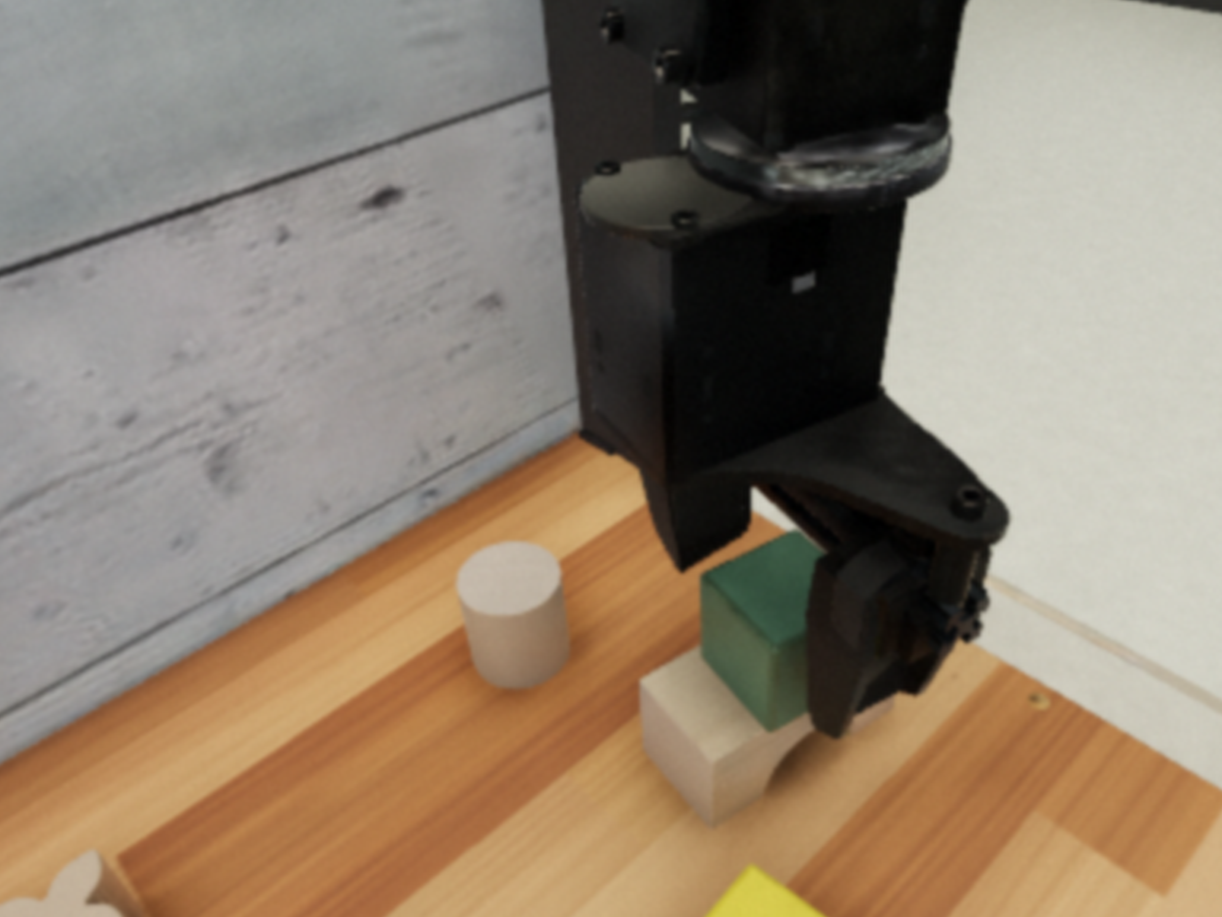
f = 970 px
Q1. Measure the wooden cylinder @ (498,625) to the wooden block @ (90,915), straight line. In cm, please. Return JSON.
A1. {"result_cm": 10.7}

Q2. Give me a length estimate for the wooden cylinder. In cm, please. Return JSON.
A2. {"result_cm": 4.0}

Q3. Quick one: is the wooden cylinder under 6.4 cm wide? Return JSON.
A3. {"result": true}

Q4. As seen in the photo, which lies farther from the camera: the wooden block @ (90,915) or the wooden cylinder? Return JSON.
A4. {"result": "wooden cylinder"}

